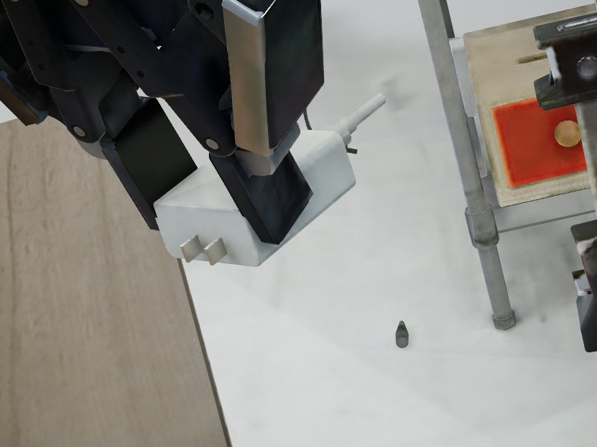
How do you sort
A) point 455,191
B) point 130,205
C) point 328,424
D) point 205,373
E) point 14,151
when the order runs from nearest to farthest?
point 205,373 < point 130,205 < point 14,151 < point 328,424 < point 455,191

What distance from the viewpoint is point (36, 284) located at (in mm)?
852

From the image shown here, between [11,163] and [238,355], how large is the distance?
130.2cm

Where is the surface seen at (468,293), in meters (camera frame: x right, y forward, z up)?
(0.164, 2.247, -0.068)

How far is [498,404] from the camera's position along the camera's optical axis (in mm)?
2055

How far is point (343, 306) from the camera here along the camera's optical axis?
2286 millimetres

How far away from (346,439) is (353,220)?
16.96 inches

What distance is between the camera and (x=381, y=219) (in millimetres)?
2435

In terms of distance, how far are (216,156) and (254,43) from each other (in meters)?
0.07

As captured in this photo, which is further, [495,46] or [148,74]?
[495,46]

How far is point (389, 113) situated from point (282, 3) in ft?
6.87

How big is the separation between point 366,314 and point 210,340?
0.521ft

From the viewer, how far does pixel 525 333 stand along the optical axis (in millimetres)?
2154

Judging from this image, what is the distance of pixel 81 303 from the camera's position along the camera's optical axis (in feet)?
2.72

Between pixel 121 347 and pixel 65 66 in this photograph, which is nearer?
pixel 65 66

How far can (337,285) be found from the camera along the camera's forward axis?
7.636 feet

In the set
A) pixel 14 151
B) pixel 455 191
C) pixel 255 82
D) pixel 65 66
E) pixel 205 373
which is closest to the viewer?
pixel 255 82

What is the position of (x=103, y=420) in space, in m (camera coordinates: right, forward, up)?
(-0.063, 0.751, -0.064)

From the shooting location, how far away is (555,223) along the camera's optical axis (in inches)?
91.80

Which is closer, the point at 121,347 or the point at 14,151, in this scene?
the point at 121,347

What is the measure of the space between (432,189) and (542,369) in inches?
16.55

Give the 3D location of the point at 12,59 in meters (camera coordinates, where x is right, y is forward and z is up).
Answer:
(-0.083, 0.674, 0.048)

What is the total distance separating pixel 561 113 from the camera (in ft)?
6.77
